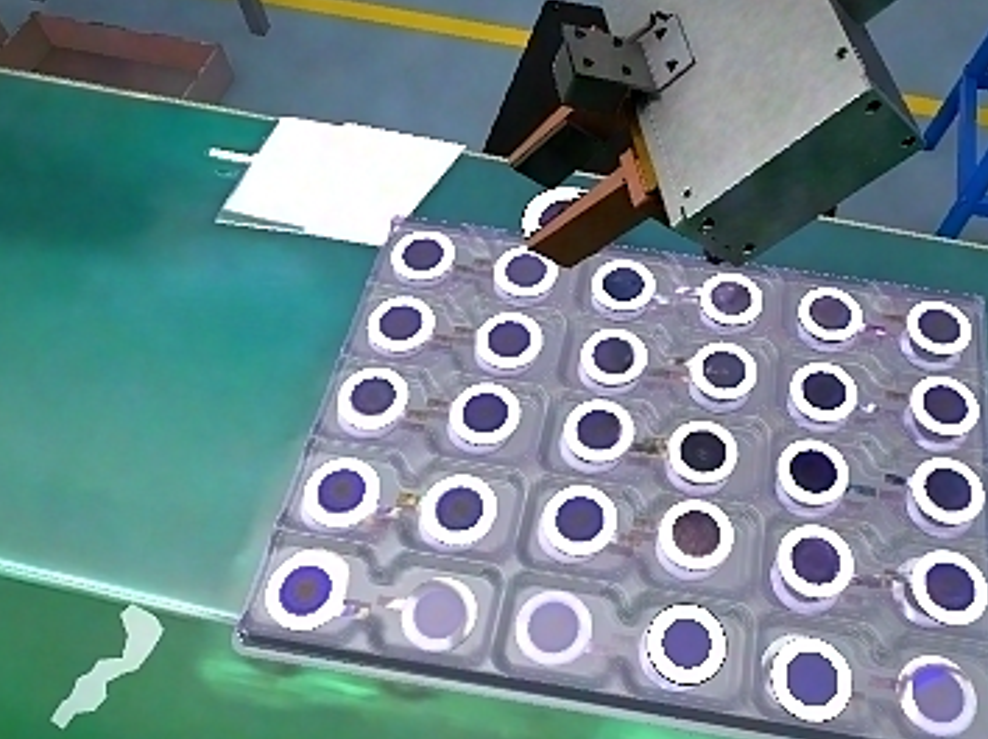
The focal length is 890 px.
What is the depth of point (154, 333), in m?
0.610
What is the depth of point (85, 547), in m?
0.530
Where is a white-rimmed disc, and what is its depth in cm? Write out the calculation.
Position in the image: (701, 447)
Edge pixels: (672, 471), (716, 424)
Span in pixels = √((716 - 672)² + (471 - 424)²) = 64 px
True span ≈ 4.1 cm
Depth = focal length × true span / span in pixels = 890 × 4.1 / 64 = 57.0 cm
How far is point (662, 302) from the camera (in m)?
0.595
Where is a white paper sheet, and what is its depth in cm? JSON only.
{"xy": [369, 174], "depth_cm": 68.7}
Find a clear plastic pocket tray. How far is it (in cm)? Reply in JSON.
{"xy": [433, 631], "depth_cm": 48.1}
